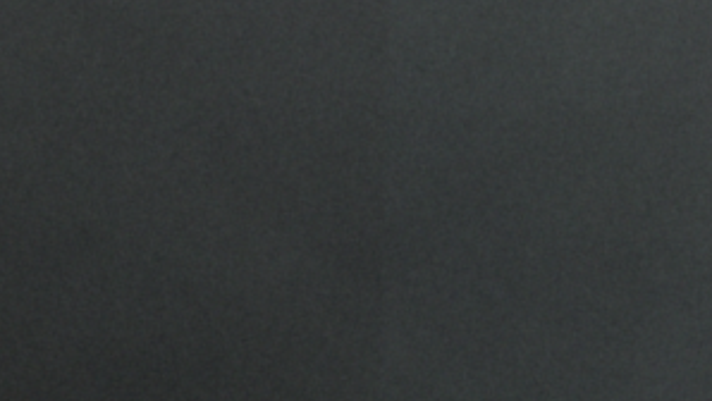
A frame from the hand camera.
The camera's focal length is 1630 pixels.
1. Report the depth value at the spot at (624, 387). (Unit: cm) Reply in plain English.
The spot at (624, 387) is at a depth of 2.7 centimetres.
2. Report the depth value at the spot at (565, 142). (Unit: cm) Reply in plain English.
The spot at (565, 142) is at a depth of 2.5 centimetres.
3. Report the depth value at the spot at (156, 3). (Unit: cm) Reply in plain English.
The spot at (156, 3) is at a depth of 2.4 centimetres.
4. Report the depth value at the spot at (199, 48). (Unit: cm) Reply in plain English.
The spot at (199, 48) is at a depth of 2.4 centimetres.
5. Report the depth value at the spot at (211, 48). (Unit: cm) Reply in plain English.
The spot at (211, 48) is at a depth of 2.4 centimetres.
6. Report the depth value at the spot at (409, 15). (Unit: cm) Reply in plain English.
The spot at (409, 15) is at a depth of 2.4 centimetres.
